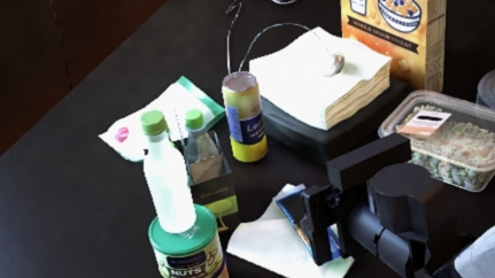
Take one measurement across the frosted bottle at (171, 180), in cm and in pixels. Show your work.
Real size ≈ 4.6 cm
Opposite edges: (148, 186), (187, 177)
Size in pixels = √((187 - 148)² + (186 - 177)²) = 40 px
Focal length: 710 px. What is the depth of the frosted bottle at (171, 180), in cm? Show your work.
Distance = focal length × real size / size in pixels = 710 × 4.6 / 40 = 81.6 cm
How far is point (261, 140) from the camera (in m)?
1.14
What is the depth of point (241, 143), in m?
1.13
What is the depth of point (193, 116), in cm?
99.9
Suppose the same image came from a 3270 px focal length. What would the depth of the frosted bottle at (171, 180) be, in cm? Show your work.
Distance = focal length × real size / size in pixels = 3270 × 4.6 / 40 = 376.0 cm
